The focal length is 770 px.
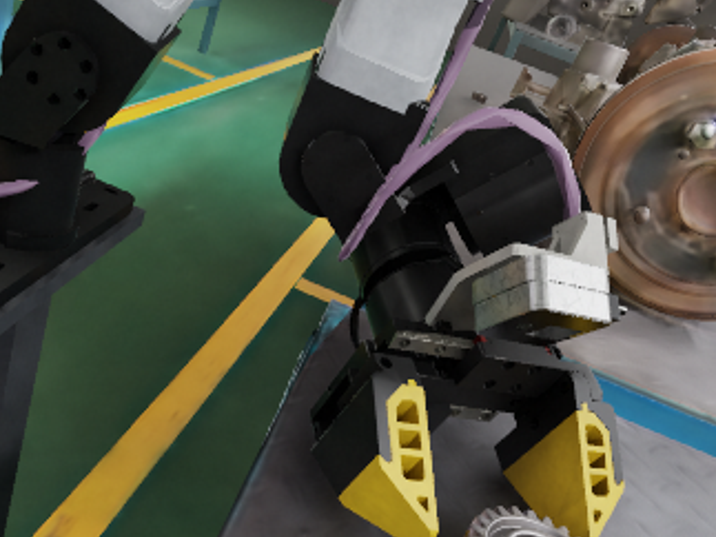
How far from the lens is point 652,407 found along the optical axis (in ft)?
1.922

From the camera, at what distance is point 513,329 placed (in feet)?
1.074

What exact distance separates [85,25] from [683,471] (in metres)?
0.433

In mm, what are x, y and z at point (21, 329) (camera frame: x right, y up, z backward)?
(-204, -37, -442)

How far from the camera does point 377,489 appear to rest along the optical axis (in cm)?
30.9

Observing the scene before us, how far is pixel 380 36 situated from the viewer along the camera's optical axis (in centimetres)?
36.9

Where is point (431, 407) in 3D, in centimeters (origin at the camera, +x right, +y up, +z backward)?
(3.5, -7.0, -38.6)

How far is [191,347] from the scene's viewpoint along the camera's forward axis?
5.538 feet

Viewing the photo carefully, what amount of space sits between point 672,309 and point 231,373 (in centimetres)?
109.5

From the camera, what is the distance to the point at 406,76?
37.4 cm

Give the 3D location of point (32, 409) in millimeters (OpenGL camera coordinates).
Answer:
(-590, -254, -1308)

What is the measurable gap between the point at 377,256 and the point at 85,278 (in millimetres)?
1509

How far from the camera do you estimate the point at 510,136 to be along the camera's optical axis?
404mm

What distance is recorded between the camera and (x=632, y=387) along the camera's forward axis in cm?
59.2

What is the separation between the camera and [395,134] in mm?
385
